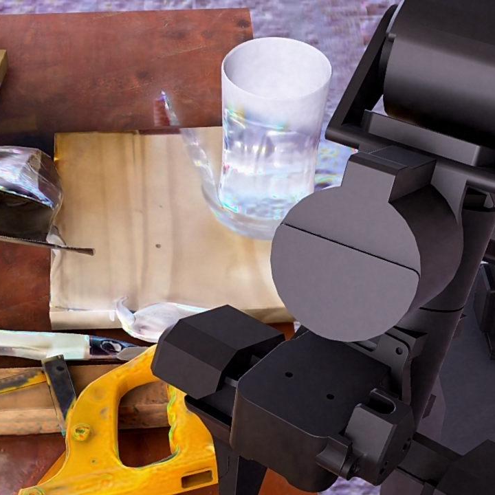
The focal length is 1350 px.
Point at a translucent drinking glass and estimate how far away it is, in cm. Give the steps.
Position in the image: (280, 137)
Endpoints: (252, 227), (282, 37)
Size in the image = √((282 − 252)² + (227 − 37)²) = 192 px
Real size ≈ 14.1 cm
Distance from the camera = focal length × real size / size in the image = 1350 × 14.1 / 192 = 99.1 cm
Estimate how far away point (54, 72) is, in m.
1.205
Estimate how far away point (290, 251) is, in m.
0.498
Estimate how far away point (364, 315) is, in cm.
48.9
